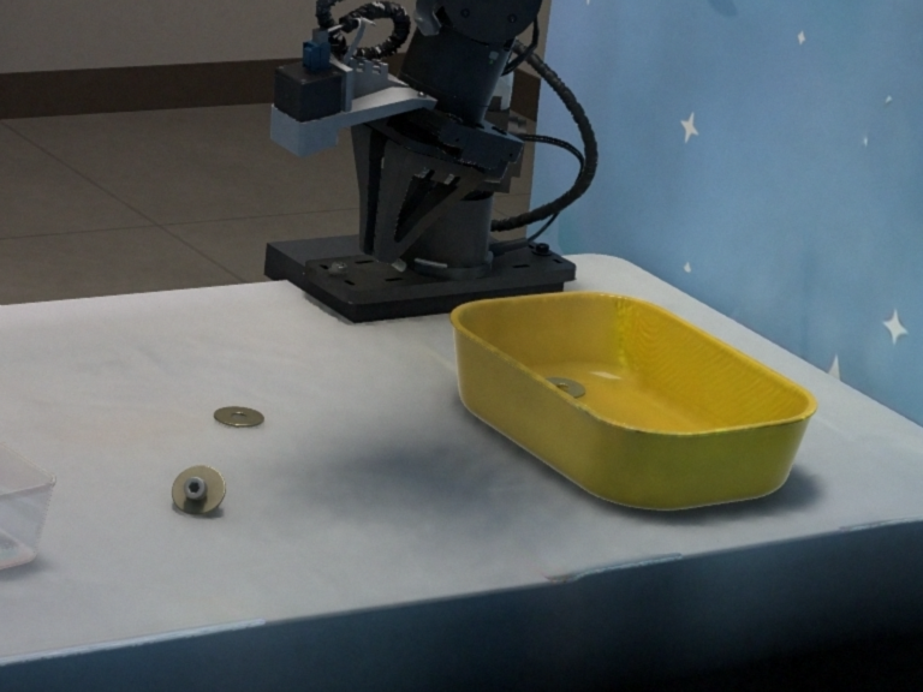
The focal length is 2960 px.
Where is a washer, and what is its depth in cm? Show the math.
Location: (216, 490)
Edges: (179, 509), (218, 471)
Size in the image = sqrt((218 - 179)**2 + (509 - 471)**2) = 54 px
Actual size ~ 3.2 cm
Distance from the camera = focal length * actual size / size in the image = 2960 * 3.2 / 54 = 175.4 cm
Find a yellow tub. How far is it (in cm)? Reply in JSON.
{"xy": [713, 418], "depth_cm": 194.8}
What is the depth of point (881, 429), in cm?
199.8
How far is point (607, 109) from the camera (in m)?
2.301
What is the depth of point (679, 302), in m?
2.208
